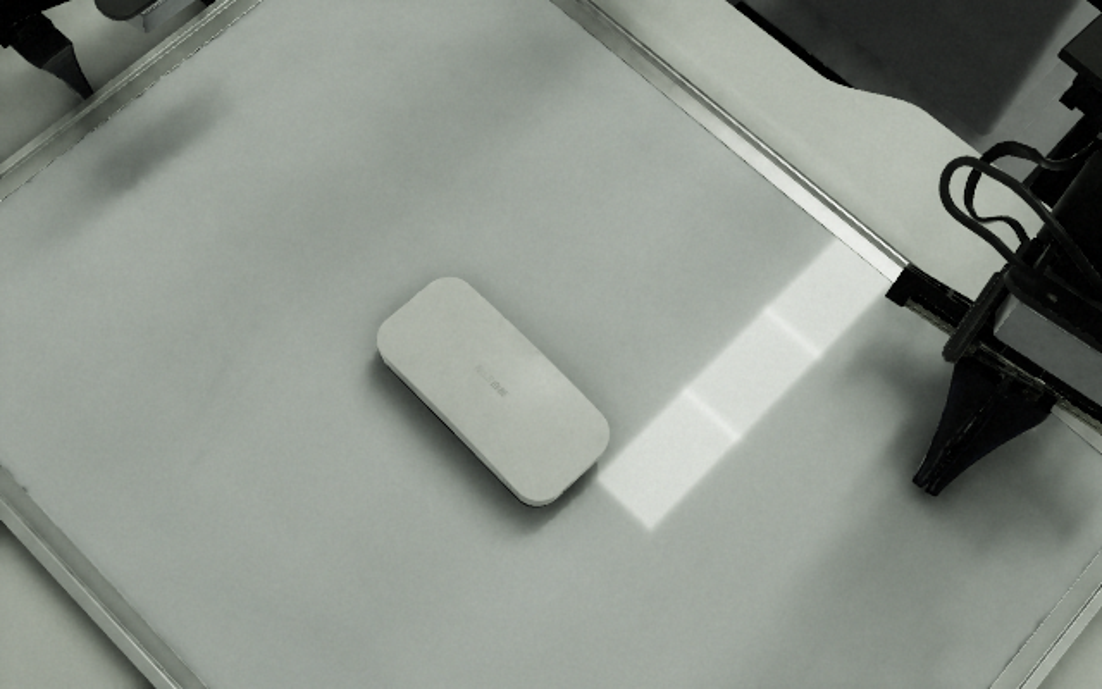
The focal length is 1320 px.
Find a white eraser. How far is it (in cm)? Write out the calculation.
Location: (541, 440)
Endpoints: (406, 303), (579, 476)
Apparent size = √((579 − 406)² + (476 − 303)²) = 245 px
Real size ≈ 12.9 cm
Distance = focal length × real size ÷ apparent size = 1320 × 12.9 ÷ 245 = 69.5 cm
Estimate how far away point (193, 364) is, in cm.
70.2
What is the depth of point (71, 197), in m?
0.736
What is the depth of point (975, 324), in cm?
63.5
